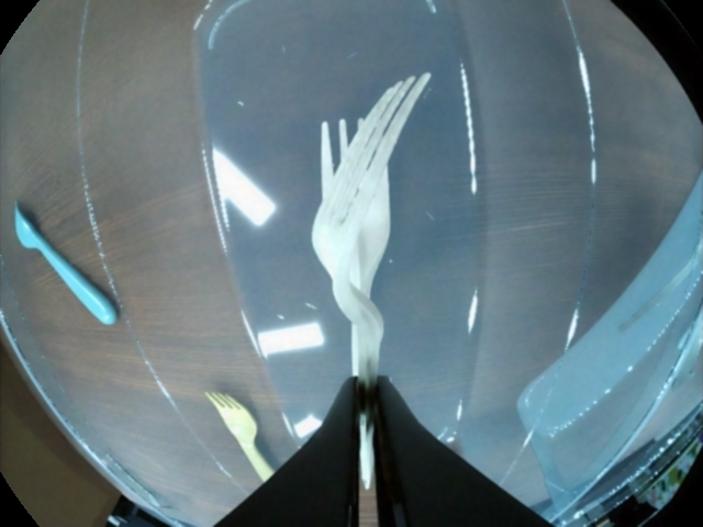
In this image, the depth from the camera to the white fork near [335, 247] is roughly 5 cm.
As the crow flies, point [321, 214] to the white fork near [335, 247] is 2 cm.
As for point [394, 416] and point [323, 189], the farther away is point [323, 189].
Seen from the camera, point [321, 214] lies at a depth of 7 cm.
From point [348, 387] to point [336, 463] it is 4 cm.
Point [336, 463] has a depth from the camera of 4 cm.
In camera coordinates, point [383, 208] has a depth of 11 cm.
